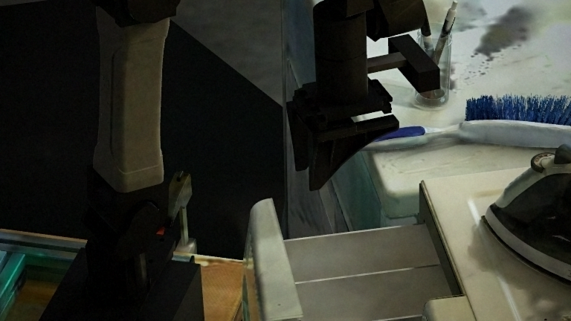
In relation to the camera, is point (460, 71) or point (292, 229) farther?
point (292, 229)

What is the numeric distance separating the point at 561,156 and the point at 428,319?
224mm

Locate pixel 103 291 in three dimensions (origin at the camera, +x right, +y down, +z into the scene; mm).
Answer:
(-194, 140, 2125)

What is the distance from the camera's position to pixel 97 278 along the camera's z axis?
2118mm

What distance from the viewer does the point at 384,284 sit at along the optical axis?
2.246 metres

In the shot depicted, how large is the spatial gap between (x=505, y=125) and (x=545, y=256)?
37.2 centimetres

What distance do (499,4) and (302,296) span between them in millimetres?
737

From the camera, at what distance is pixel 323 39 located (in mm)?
2133

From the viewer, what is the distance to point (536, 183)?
214.6cm

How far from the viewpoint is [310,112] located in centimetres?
216.9

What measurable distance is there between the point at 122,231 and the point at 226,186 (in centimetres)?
201.8

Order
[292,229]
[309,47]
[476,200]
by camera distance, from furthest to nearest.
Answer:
[292,229] > [309,47] > [476,200]

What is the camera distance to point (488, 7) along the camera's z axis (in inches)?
110.39

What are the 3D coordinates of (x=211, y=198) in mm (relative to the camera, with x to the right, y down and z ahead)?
(-151, 76, 4059)

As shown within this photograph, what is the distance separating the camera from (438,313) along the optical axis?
210.6 cm

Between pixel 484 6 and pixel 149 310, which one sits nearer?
pixel 149 310

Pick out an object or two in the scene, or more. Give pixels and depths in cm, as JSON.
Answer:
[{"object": "click pen", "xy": [448, 24], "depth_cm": 254.0}]

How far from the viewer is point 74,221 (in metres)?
4.011
